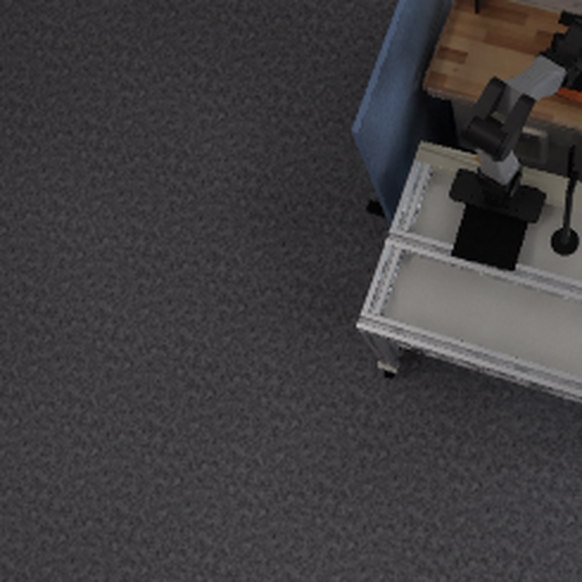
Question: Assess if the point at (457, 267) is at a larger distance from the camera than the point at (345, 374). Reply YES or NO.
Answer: NO.

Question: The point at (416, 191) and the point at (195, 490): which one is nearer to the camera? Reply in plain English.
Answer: The point at (416, 191) is nearer.

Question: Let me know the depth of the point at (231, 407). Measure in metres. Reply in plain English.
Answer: Depth: 3.14 metres.

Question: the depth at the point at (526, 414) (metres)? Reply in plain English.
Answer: Roughly 2.98 metres.

